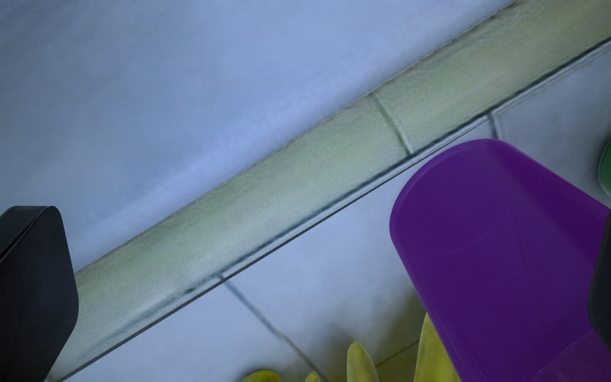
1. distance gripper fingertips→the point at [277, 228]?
9.6 centimeters.
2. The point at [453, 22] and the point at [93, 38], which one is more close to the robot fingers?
The point at [453, 22].
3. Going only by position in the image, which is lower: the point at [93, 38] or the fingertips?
The fingertips.
